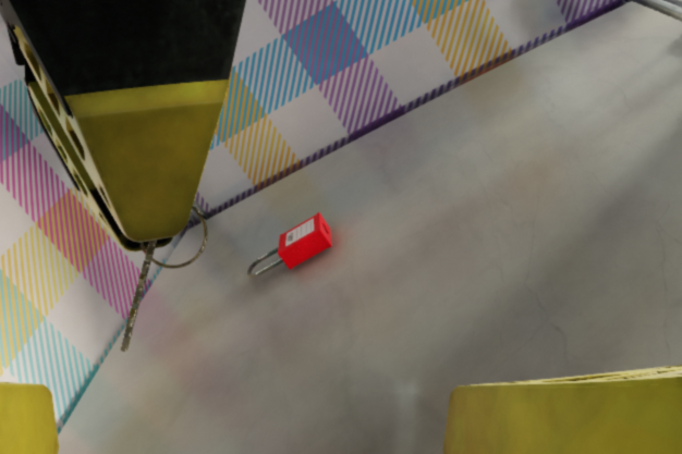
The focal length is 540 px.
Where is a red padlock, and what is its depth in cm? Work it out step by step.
Pixel: (309, 243)
Endpoints: (247, 274), (328, 227)
Apparent size = √((328 - 247)² + (274 - 227)²) = 94 px
Real size ≈ 8.9 cm
Distance from the camera = focal length · real size / apparent size = 540 · 8.9 / 94 = 51.1 cm
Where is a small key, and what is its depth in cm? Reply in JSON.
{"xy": [149, 252], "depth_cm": 13.3}
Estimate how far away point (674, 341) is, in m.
0.184
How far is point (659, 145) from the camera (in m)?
0.285
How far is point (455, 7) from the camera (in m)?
0.623
